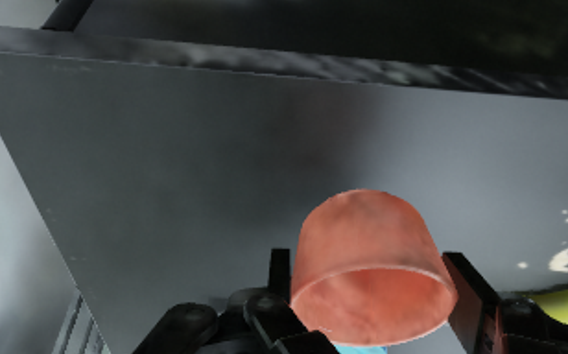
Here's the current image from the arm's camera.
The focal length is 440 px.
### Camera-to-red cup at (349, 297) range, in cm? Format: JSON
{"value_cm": 18.1}

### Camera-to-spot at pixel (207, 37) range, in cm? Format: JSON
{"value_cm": 18.9}

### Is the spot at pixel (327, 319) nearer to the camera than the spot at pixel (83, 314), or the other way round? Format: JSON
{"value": "spot at pixel (327, 319)"}

